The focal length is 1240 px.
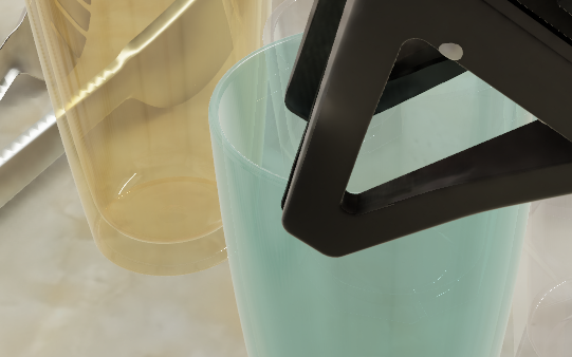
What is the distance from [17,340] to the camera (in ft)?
1.315

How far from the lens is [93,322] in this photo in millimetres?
406

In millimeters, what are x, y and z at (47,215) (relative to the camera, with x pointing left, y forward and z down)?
(88, 456, 14)

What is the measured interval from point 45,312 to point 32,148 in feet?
0.213

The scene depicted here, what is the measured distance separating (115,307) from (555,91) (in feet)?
0.793

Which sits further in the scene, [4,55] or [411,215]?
[4,55]

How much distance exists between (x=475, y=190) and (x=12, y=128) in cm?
31.6

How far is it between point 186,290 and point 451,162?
0.199 meters

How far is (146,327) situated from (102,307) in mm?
19

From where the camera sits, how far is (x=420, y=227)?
0.782 ft

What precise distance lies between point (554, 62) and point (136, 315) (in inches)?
9.47

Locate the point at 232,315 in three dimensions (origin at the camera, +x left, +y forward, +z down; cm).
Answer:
(1.8, 40.7, 4.5)

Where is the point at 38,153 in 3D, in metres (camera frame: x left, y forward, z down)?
(0.089, 0.447, -0.009)

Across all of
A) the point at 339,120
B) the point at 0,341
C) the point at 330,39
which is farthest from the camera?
the point at 0,341

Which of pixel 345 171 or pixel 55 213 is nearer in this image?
pixel 345 171

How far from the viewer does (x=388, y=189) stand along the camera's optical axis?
9.43 inches

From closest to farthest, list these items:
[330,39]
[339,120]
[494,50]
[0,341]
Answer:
[494,50], [339,120], [330,39], [0,341]

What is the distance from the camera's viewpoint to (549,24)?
0.637 ft

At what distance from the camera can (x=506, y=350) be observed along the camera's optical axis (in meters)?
0.389

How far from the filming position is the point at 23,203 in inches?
18.22

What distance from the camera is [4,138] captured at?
500 mm

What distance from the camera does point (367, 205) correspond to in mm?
240

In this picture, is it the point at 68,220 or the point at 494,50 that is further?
the point at 68,220
